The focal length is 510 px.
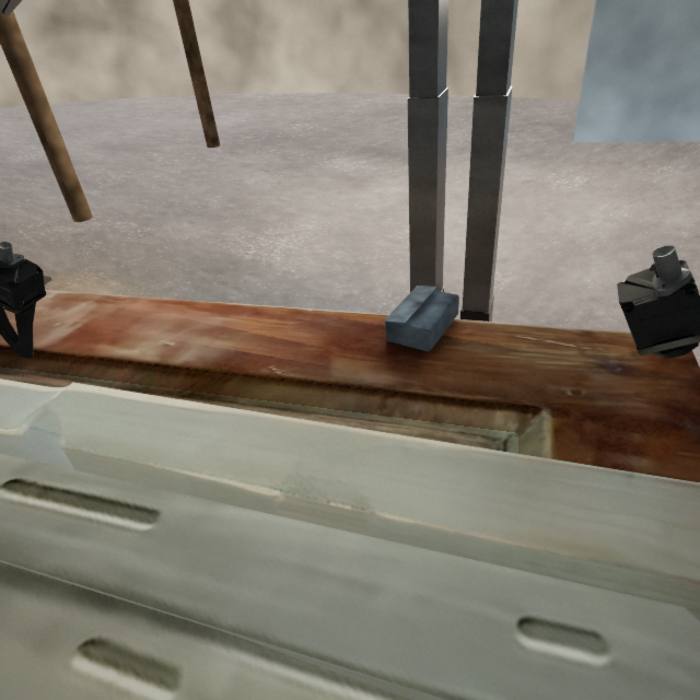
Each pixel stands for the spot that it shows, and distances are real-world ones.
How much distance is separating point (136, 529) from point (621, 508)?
0.277 meters

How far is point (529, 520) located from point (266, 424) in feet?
0.605

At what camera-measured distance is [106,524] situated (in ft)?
1.003

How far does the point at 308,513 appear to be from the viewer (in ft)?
1.034

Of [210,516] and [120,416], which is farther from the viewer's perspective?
[120,416]

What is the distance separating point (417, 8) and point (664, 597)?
710 mm

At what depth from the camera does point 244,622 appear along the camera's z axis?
24.9 cm

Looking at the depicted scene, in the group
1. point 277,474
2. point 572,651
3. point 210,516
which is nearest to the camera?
point 572,651

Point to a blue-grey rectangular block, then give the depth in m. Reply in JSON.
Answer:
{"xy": [429, 321], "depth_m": 0.522}

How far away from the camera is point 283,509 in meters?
0.321

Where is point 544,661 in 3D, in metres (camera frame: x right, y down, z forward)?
(0.084, 0.135, 0.221)

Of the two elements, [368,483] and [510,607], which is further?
[368,483]

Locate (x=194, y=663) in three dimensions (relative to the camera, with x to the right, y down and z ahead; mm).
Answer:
(-73, 146, 238)

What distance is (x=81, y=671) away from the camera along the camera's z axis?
0.789 ft

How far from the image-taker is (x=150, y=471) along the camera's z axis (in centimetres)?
34.8

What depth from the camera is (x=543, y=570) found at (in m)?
0.275

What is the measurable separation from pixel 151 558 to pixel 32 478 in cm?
12.3

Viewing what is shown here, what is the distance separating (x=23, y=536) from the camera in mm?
305
